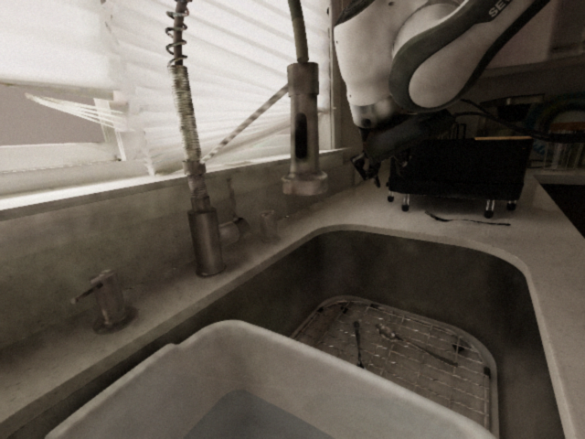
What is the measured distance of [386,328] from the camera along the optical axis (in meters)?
0.587

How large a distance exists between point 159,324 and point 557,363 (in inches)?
17.41

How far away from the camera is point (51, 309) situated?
357 mm

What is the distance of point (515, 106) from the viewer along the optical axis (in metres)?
1.254

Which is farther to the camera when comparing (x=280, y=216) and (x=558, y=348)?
(x=280, y=216)

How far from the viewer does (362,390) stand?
0.953 ft

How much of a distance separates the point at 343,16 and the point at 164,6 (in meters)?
0.294

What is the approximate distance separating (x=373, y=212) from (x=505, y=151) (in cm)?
32.4

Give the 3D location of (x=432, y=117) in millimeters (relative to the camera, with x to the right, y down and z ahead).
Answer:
(225, -163, 419)

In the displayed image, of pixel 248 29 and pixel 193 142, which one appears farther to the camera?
pixel 248 29

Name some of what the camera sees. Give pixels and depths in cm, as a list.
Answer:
- sink grid [486,420]: 40.7 cm
- faucet [202,233]: 43.2 cm
- spoon [389,334]: 57.9 cm
- dish rack [468,187]: 64.1 cm
- tap spout [302,128]: 26.0 cm

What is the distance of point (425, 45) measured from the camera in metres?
0.290

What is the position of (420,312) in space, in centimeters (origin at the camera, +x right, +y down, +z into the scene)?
(30.9, 22.5, 63.4)

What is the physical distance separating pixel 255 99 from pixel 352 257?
0.474m

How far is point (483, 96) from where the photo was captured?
1.623m

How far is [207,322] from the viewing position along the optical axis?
0.412 m

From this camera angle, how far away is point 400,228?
62.2 cm

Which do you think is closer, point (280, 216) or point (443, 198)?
point (280, 216)
